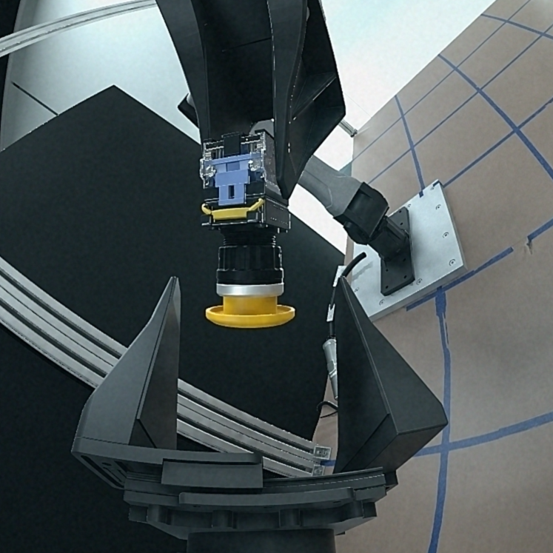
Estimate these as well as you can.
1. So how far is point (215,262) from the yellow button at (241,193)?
106.3cm.
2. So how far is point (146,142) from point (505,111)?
124.8cm.
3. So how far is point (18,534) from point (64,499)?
15.0cm.
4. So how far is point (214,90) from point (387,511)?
45.6cm.
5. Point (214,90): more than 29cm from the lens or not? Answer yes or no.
No.
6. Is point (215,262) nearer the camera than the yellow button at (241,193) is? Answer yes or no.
No.
